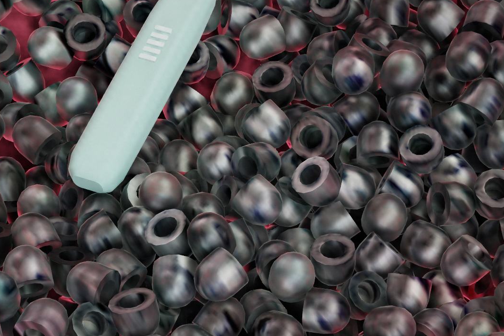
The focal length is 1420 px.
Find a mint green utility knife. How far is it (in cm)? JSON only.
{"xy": [97, 166], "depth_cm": 42.3}
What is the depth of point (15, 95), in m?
0.466
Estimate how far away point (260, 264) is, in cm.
41.9
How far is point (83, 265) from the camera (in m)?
0.402
